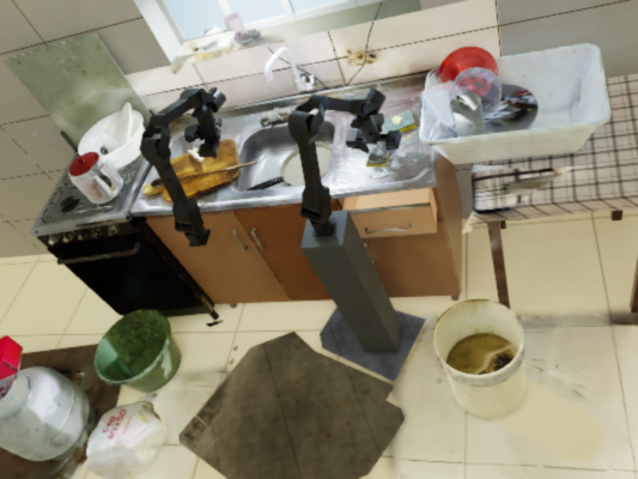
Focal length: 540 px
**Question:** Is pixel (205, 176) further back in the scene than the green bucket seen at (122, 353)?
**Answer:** No.

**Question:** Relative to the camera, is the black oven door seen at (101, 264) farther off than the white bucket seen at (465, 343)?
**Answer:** Yes.

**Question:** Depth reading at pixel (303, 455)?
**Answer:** 6.9 ft.

